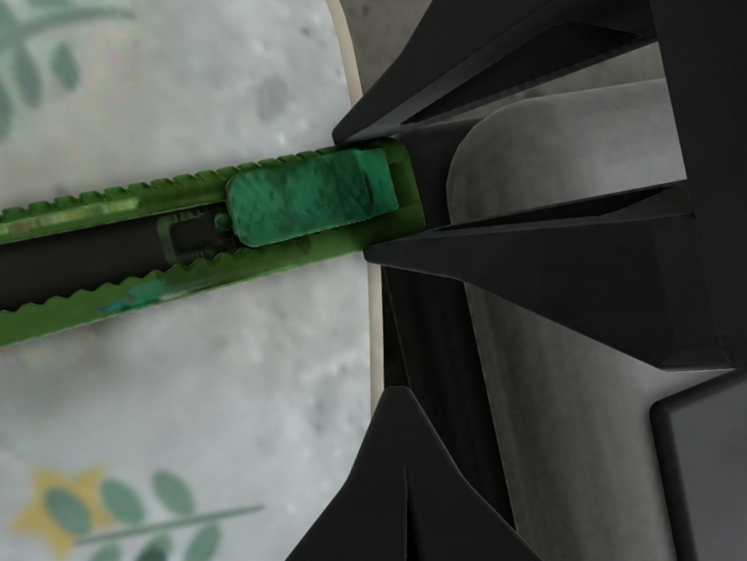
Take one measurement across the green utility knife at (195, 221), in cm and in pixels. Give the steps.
True span ≈ 2.3 cm
Opposite edges: (183, 174), (214, 289)
Apparent span = √((214 − 183)² + (289 − 174)²) = 119 px
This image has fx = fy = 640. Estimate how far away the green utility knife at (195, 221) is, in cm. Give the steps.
Distance from the camera = focal length × true span / apparent span = 640 × 2.3 / 119 = 12.4 cm
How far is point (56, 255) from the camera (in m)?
0.118
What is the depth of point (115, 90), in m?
0.145
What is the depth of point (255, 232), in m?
0.126
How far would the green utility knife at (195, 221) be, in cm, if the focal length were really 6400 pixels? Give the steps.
Distance from the camera = focal length × true span / apparent span = 6400 × 2.3 / 119 = 123.7 cm
